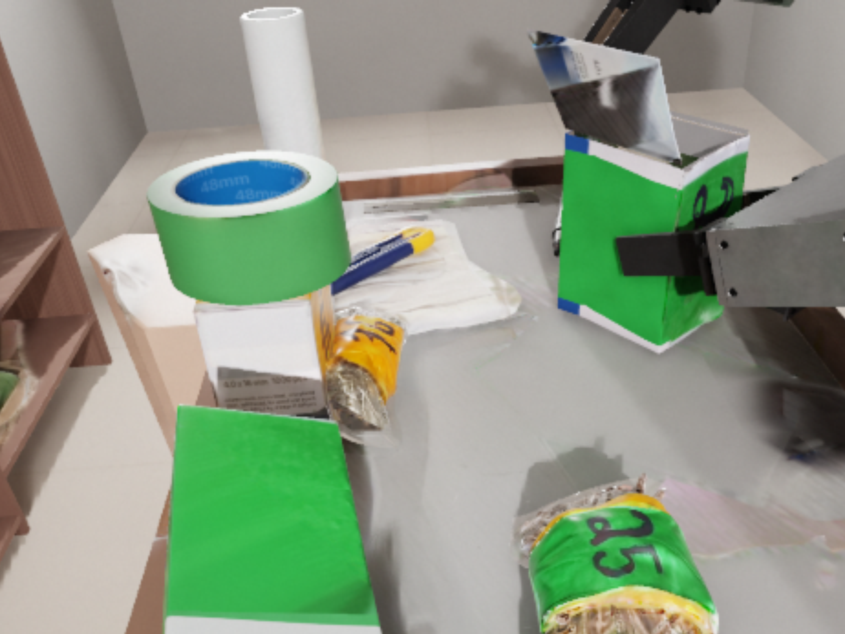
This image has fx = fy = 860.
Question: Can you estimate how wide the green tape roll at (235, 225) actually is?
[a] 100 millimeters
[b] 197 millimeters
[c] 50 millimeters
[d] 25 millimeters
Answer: [a]

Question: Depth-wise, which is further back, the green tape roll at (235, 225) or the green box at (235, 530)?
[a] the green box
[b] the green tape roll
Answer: [b]

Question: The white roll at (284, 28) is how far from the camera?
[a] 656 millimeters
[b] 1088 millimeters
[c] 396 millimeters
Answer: [a]

